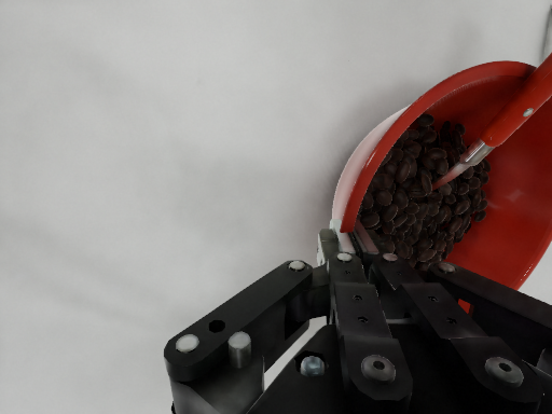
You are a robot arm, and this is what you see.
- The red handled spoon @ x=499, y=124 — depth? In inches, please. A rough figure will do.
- 6 in
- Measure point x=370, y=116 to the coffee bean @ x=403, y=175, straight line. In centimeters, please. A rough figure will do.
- 4 cm
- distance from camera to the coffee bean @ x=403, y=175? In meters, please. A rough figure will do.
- 0.19 m
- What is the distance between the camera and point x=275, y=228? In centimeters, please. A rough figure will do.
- 20 cm
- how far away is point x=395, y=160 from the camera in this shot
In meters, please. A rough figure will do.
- 0.19 m
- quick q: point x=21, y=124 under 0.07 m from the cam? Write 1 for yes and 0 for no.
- 0
